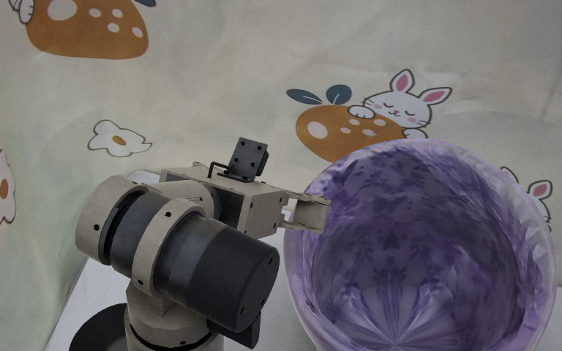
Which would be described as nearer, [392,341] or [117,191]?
[117,191]

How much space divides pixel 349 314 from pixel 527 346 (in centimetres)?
35.6

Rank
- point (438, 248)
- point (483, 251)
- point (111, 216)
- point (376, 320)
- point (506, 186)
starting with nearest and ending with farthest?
1. point (111, 216)
2. point (506, 186)
3. point (483, 251)
4. point (438, 248)
5. point (376, 320)

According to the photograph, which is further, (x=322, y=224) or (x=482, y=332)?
(x=482, y=332)

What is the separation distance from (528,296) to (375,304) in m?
0.325

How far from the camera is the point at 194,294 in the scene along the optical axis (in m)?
0.504

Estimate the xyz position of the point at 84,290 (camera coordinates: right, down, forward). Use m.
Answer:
(-0.265, 0.156, 1.146)

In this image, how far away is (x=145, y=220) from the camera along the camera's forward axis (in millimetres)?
517

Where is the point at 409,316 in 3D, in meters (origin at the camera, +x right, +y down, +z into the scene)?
(0.167, 0.184, 1.105)

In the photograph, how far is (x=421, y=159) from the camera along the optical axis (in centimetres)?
90.4

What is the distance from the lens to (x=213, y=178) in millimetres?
698

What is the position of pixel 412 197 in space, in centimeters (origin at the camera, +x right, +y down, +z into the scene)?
(14.8, 2.5, 95.4)

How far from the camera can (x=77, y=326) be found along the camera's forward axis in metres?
1.121

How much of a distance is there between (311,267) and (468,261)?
226mm

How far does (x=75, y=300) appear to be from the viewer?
1139mm

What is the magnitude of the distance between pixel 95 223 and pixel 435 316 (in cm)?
67.9

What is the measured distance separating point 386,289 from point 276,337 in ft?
0.517

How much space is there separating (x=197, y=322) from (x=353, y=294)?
58.7 centimetres

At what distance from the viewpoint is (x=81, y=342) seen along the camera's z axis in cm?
74.3

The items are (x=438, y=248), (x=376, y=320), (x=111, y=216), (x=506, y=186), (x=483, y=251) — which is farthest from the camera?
(x=376, y=320)

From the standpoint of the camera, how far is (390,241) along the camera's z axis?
40.89 inches

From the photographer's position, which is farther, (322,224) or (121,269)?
(322,224)

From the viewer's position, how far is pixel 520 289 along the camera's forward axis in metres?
0.833
